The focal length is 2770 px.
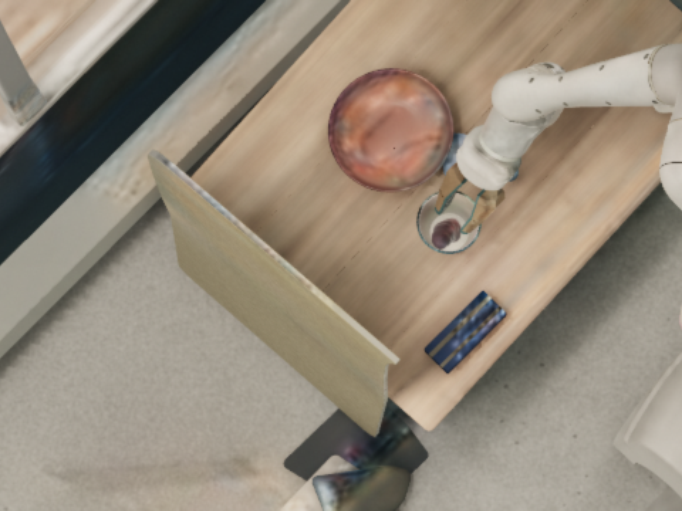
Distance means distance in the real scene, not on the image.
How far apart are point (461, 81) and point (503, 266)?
1.044 ft

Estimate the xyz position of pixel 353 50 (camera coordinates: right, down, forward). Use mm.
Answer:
(20, -343, 4635)

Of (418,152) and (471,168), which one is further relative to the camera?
(418,152)

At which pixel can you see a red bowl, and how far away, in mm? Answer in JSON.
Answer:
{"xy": [399, 128], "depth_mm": 4606}

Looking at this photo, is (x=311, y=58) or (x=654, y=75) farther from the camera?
(x=311, y=58)

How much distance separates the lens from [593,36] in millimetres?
4621

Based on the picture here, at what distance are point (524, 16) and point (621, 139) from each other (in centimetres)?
26.3

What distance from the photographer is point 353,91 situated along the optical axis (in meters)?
4.589

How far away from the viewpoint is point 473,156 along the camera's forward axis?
14.157 ft

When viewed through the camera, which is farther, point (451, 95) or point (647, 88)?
point (451, 95)

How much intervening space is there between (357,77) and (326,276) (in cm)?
33.8

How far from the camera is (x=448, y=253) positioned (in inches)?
175.44

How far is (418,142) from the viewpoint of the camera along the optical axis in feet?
15.096

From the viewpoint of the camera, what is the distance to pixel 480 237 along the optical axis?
458.5cm

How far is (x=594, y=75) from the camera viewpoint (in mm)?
4091

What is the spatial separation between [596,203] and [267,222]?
1.786 feet

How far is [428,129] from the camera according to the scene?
4.600 metres

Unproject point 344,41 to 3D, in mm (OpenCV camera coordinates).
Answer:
(6, -358, 4637)
